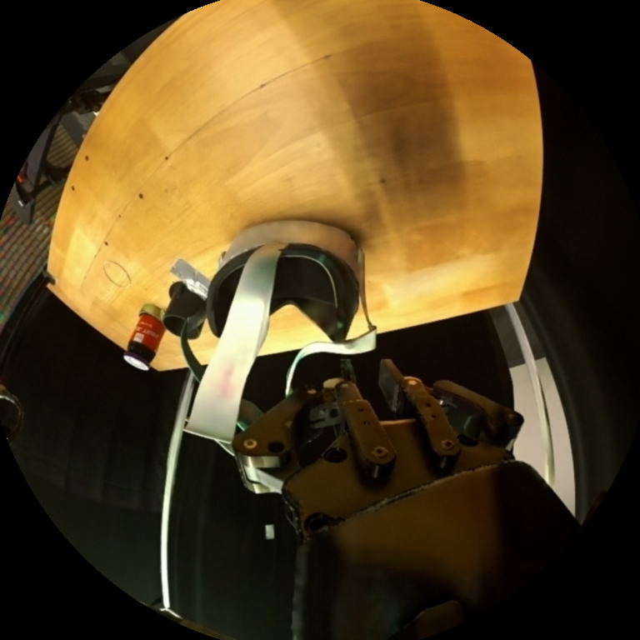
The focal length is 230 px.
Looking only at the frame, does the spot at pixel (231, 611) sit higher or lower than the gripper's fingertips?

lower

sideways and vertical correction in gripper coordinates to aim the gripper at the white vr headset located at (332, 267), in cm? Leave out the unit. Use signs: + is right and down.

[-2.3, -7.5]

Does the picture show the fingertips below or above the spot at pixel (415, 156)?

below

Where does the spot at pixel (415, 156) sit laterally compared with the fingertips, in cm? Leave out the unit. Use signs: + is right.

6.9

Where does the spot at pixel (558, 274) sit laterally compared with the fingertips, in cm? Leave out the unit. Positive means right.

36.6

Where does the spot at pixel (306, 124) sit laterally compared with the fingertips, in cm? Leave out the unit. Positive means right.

-4.7

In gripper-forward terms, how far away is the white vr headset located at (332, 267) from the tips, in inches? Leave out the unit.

1.8

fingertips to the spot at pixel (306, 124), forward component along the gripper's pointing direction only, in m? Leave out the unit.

0.058

